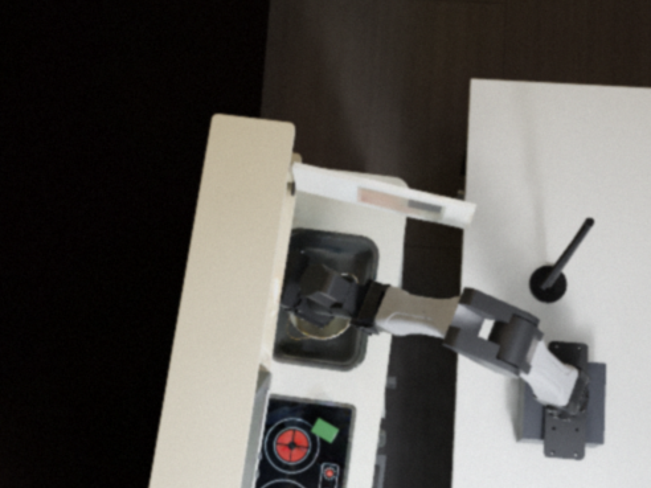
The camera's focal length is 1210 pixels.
[request] does the point at (x=312, y=322) sit closer to the lens than the point at (x=246, y=284) does
[reply] No
[request] Please report the distance between the lens and the point at (x=73, y=274).
[reply] 9.0ft
[request] How do the point at (x=119, y=56) and the point at (x=278, y=407) compare, which is closer to the camera?
[reply] The point at (x=278, y=407)
[request] For the point at (x=172, y=218) and the point at (x=229, y=390), which is farther from the camera?
[reply] The point at (x=172, y=218)
[request] Q: distance between the point at (x=73, y=274) and the point at (x=172, y=218)?
[reply] 0.8ft
[request] how far the point at (x=312, y=322) from the point at (x=229, y=390)
[reply] 1.3ft
